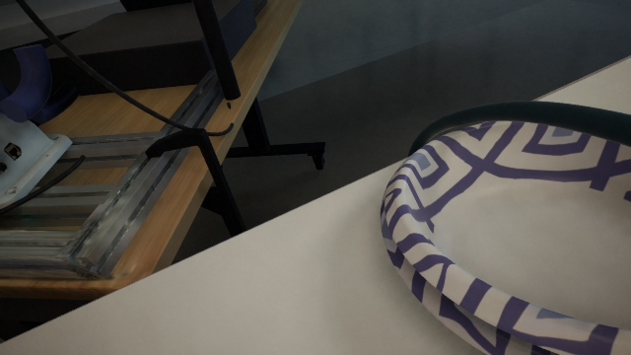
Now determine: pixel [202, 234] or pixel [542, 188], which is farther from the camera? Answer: pixel [202, 234]
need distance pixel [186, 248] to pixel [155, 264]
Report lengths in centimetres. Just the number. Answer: 113.2
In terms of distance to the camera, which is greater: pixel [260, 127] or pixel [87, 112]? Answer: pixel [260, 127]
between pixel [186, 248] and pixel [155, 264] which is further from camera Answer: pixel [186, 248]
